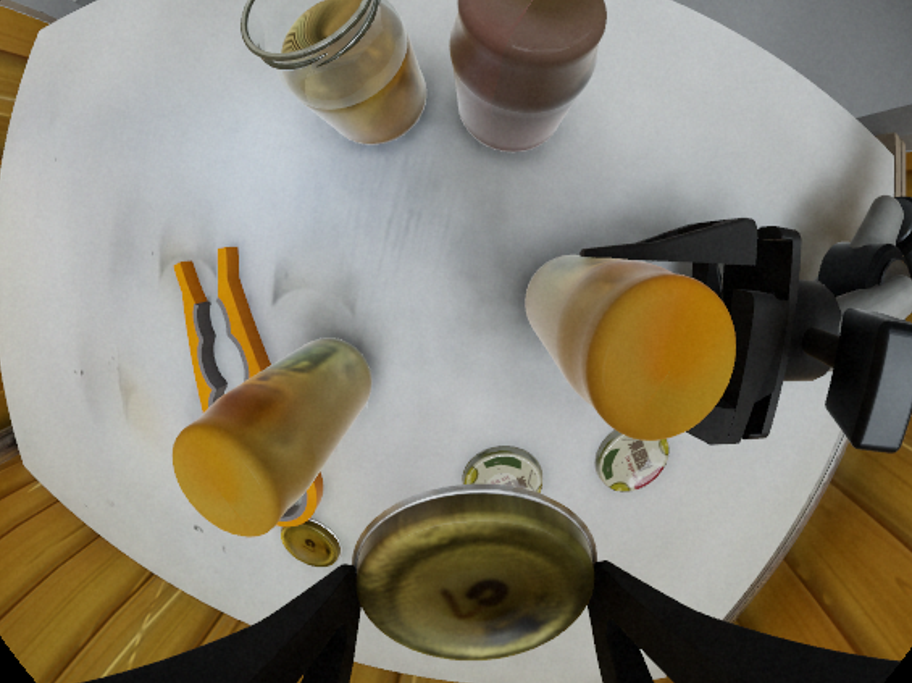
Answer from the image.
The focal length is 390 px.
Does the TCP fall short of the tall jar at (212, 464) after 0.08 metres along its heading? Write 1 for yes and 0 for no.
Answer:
0
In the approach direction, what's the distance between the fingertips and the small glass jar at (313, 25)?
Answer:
roughly 0.077 metres
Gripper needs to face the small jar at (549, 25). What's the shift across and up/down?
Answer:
right by 0.026 metres / up by 0.155 metres
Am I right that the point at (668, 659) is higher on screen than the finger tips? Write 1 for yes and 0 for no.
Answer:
0
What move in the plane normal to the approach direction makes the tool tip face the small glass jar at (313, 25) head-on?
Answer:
left by 0.068 metres / up by 0.184 metres
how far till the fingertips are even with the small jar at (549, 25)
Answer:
roughly 0.045 metres
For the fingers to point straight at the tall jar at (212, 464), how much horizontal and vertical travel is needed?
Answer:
left by 0.094 metres / up by 0.005 metres
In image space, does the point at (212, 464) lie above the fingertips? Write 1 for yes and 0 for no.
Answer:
1
